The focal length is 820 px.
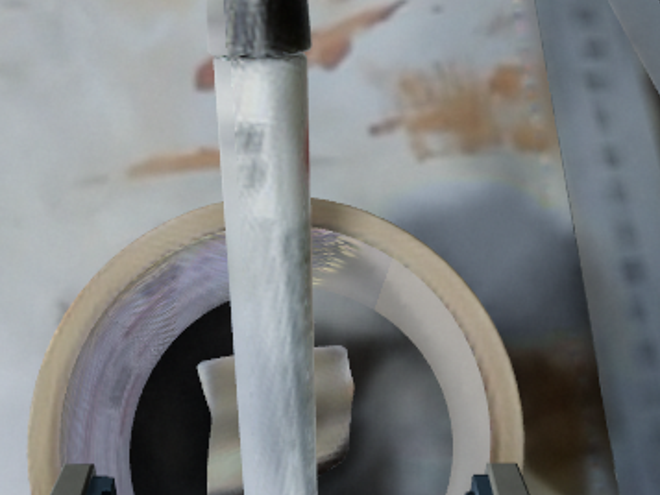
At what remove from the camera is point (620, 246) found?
0.648ft

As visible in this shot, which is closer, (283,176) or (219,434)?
(283,176)

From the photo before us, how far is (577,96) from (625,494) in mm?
96

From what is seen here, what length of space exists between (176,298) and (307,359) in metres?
0.04

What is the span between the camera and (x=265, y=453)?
15.3cm

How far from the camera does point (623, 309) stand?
0.19m

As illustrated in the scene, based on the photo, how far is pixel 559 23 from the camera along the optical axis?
21.3 cm

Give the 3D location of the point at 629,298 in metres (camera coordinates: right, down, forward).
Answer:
(0.071, 0.012, 0.194)

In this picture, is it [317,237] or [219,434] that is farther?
[219,434]

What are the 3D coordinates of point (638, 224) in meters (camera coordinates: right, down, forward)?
(0.074, -0.005, 0.199)

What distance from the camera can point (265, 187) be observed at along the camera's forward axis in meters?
0.13

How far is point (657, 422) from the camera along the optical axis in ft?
0.61

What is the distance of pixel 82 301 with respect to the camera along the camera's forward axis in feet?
0.49

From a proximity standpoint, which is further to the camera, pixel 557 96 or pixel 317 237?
pixel 557 96

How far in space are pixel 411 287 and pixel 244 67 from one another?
2.17 inches

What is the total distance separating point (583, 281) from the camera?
19.6 centimetres

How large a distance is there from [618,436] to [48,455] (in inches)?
4.85
